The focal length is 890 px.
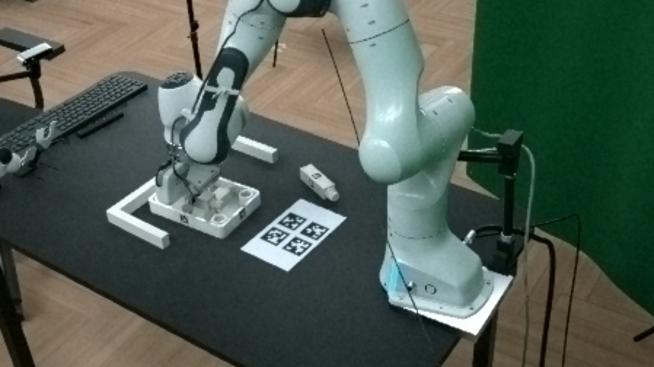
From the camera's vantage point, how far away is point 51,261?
6.150ft

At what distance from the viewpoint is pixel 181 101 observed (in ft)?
5.747

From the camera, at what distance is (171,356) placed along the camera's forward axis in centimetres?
263.7

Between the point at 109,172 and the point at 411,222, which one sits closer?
the point at 411,222

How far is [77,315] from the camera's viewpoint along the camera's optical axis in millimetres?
2793

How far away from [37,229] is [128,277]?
287mm

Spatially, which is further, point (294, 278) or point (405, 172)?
point (294, 278)

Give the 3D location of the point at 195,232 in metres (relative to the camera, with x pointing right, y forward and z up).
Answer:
(-0.286, 1.935, -0.107)

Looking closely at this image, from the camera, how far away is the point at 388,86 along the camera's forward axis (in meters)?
1.482

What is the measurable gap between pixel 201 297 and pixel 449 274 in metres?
0.495

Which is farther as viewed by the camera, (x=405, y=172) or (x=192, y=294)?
(x=192, y=294)

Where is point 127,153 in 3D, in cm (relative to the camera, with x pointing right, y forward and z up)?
(-49.2, 219.4, 7.3)

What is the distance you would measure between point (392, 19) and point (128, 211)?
0.835m

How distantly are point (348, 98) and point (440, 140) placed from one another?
2.301 metres

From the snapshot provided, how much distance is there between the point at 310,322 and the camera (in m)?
1.698

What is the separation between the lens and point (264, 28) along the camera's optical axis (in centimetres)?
159.1

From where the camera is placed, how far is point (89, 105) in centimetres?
234.8

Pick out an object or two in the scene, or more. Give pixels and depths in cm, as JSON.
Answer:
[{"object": "white rectangular slab", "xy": [232, 216], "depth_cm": 192.4}]
